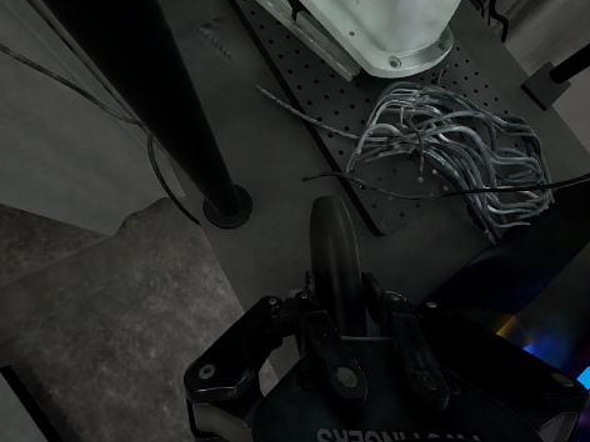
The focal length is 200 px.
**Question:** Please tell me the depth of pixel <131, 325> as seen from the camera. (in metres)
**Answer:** It's 0.901 metres away.

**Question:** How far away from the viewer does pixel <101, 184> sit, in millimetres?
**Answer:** 756 millimetres from the camera.

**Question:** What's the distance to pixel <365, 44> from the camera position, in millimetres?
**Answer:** 227 millimetres from the camera.

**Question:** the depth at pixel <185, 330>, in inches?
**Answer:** Approximately 36.4 inches.

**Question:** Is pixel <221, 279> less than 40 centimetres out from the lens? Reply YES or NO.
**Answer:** NO

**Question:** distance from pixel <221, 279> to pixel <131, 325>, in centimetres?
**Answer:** 41.8 centimetres

